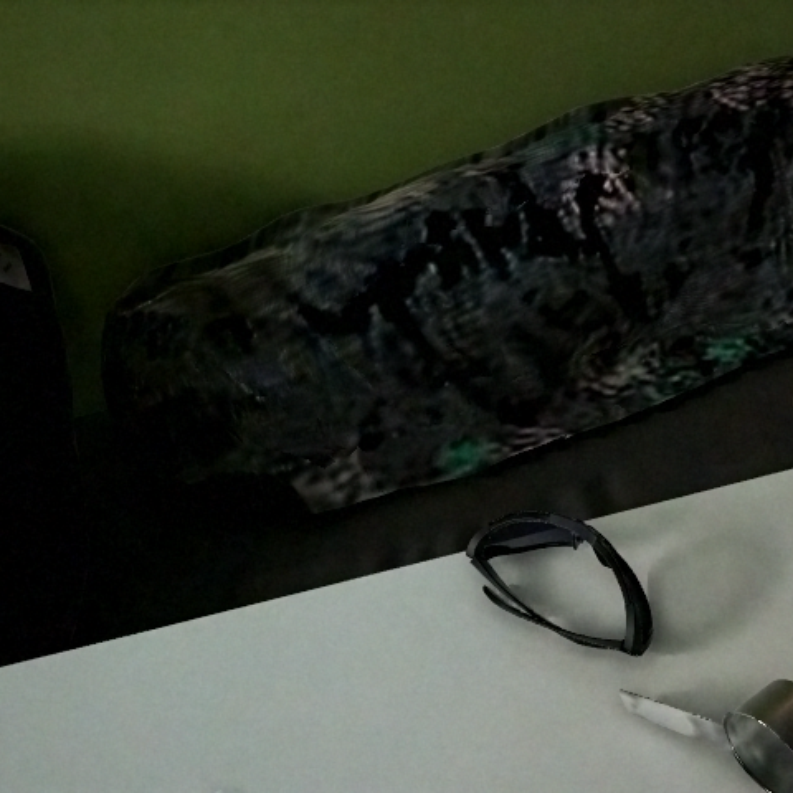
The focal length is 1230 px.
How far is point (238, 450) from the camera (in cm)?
115.8
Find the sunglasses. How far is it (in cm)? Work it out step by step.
Location: (499, 537)
Edge pixels: (544, 627), (590, 525)
Size in pixels = sqrt((590 - 544)^2 + (627 - 525)^2) = 112 px
Actual size: about 6.2 cm
Depth = focal length * actual size / size in pixels = 1230 * 6.2 / 112 = 68.1 cm
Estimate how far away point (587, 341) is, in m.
1.14
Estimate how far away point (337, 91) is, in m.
1.20
